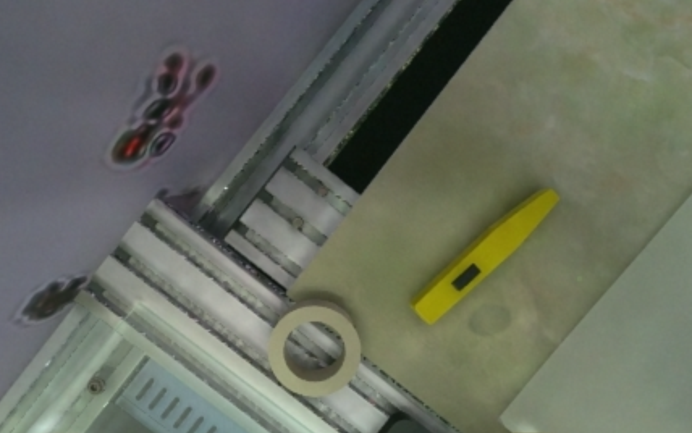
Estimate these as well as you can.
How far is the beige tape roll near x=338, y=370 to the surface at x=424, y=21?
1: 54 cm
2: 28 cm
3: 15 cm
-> 2: 28 cm
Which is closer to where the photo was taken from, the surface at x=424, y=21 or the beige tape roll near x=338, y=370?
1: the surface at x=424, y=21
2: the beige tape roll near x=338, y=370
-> 2: the beige tape roll near x=338, y=370
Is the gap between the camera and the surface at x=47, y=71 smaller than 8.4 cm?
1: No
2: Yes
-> 1: No
